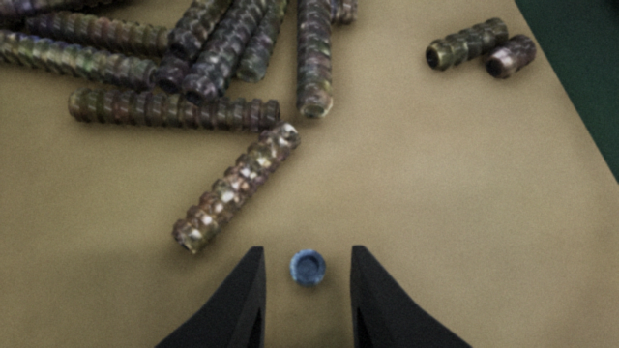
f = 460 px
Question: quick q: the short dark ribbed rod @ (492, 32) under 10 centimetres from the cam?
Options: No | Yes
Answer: No

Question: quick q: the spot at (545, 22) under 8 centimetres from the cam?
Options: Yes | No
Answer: No

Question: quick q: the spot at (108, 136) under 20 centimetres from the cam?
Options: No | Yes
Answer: Yes

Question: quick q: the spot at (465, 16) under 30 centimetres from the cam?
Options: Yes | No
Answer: Yes

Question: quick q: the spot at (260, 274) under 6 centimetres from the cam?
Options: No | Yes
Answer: No

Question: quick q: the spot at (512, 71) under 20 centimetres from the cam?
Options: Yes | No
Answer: Yes

